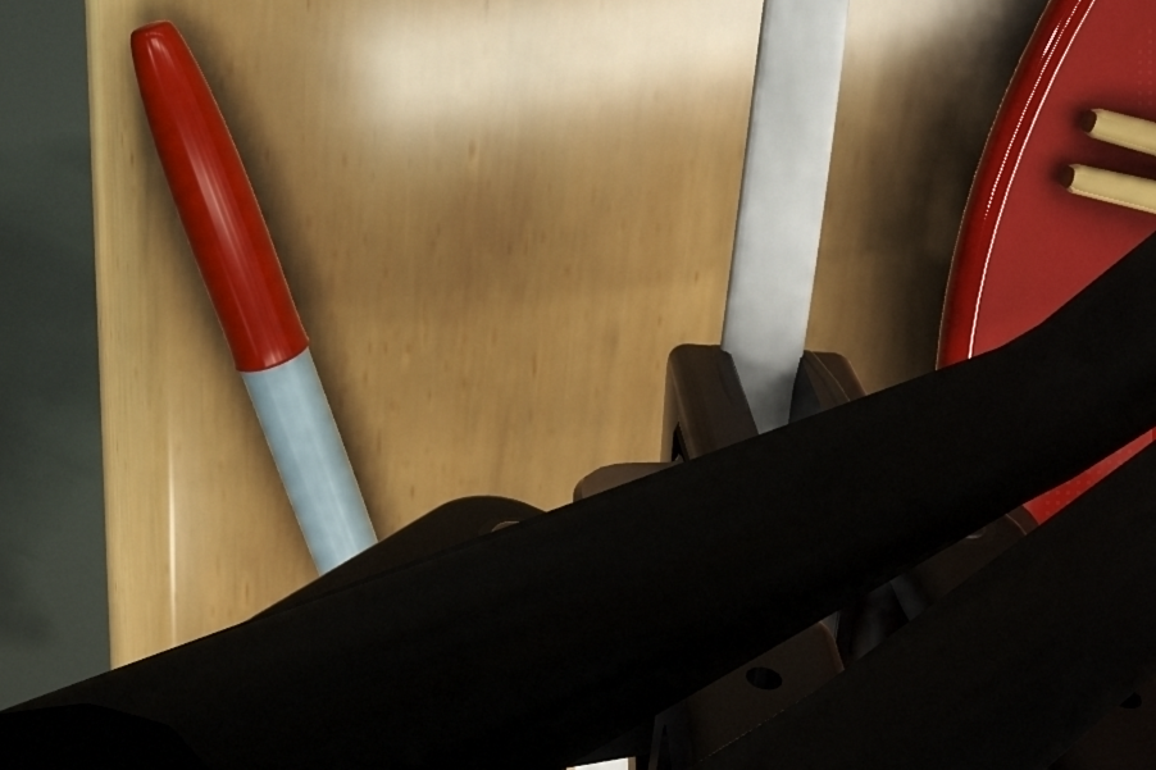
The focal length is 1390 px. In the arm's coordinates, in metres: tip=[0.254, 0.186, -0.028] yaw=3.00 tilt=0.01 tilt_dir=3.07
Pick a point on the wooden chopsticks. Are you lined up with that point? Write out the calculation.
Wooden chopsticks: at (1146, 199)
Going straight down, the gripper lands at: (693, 265)
Gap right in the image ≈ 0.055 m
Gap up in the image ≈ 0.023 m
Image right, in the arm's axes = (cos(yaw), sin(yaw)) = (cos(3.00), sin(3.00)) = (-0.990, 0.141)
Image up, in the arm's axes = (-sin(yaw), cos(yaw)) = (-0.141, -0.990)
Move = gap right × image right + gap up × image up = 0.055 × (-0.990, 0.141) + 0.023 × (-0.141, -0.990) = (-0.058, -0.015) m
Target = tip + move = (0.254, 0.186) + (-0.058, -0.015) = (0.196, 0.171) m
Length of the move = √((-0.058)² + (-0.015)²) = 0.060 m
Lined up (within 0.02 m)? 0.060 ≥ 0.02, so no
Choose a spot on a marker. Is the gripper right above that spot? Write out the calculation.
Marker: at (309, 477)
Going straight down, the gripper lands at: (693, 265)
Gap right in the image ≈ -0.059 m
Gap up in the image ≈ -0.035 m
Image right, in the arm's axes = (cos(yaw), sin(yaw)) = (cos(3.00), sin(3.00)) = (-0.990, 0.141)
Image up, in the arm's axes = (-sin(yaw), cos(yaw)) = (-0.141, -0.990)
Move = gap right × image right + gap up × image up = -0.059 × (-0.990, 0.141) + (-0.035) × (-0.141, -0.990) = (0.063, 0.026) m
Target = tip + move = (0.254, 0.186) + (0.063, 0.026) = (0.317, 0.212) m
Length of the move = √(0.063² + 0.026²) = 0.068 m
Lined up (within 0.02 m)? 0.068 ≥ 0.02, so no
